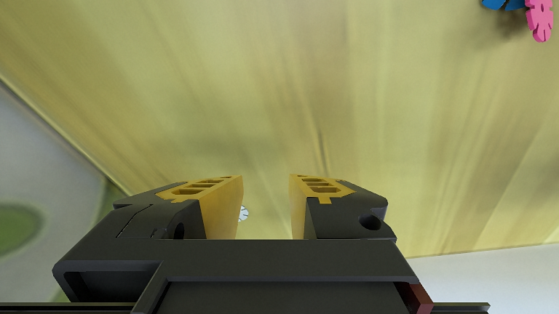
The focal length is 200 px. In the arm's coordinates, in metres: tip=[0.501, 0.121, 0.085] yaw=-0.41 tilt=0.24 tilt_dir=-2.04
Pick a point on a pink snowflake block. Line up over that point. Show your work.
Pink snowflake block: at (538, 13)
Going straight down, the gripper lands at: (270, 140)
Gap right in the image ~ 0.135 m
Gap up in the image ~ 0.088 m
Image right, in the arm's axes = (cos(yaw), sin(yaw)) = (cos(-0.41), sin(-0.41)) = (0.917, -0.399)
Image up, in the arm's axes = (-sin(yaw), cos(yaw)) = (0.399, 0.917)
Move = gap right * image right + gap up * image up = 0.135 * (0.917, -0.399) + 0.088 * (0.399, 0.917) = (0.159, 0.027) m
Goal = tip + move = (0.501, 0.121) + (0.159, 0.027) = (0.660, 0.148) m
Length of the move = sqrt(0.159**2 + 0.027**2) = 0.161 m
Lined up to begin with (within 0.02 m)? 0.161 >= 0.02, so no
